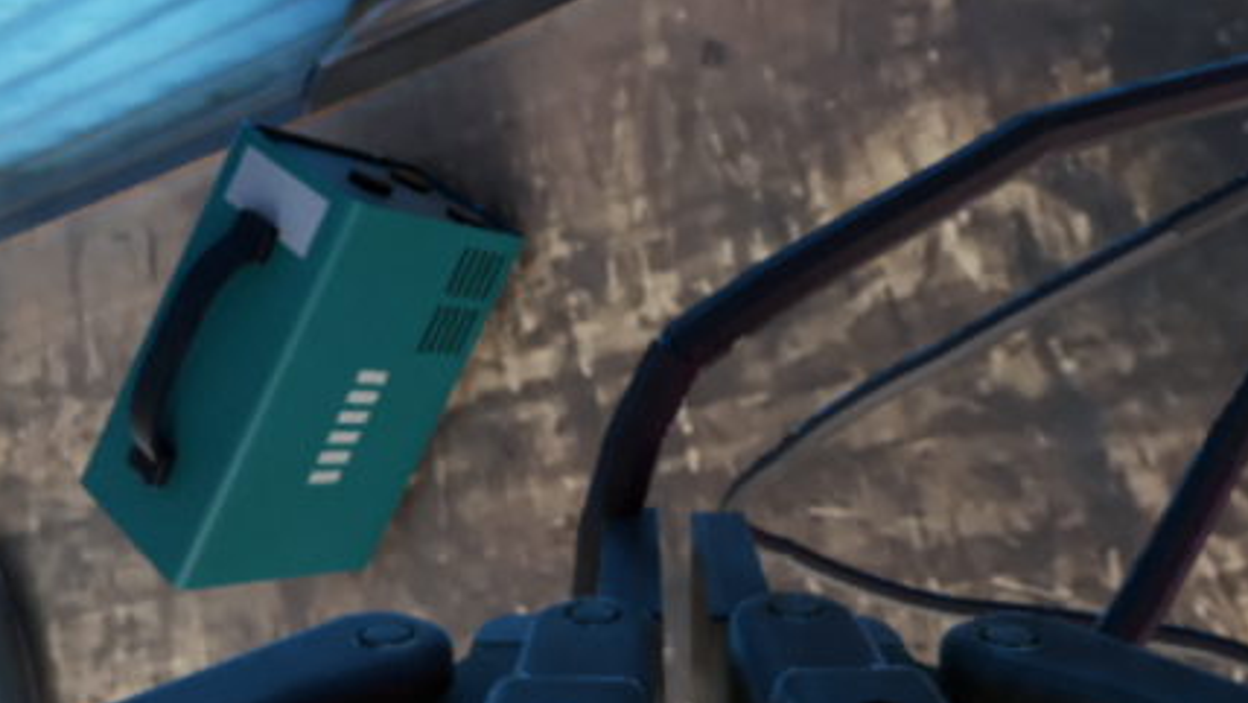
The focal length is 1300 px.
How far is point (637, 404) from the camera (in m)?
0.158
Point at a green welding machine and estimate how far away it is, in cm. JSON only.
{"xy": [284, 386], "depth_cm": 66.0}
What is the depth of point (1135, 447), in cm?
57.0
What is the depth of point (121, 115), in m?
1.062
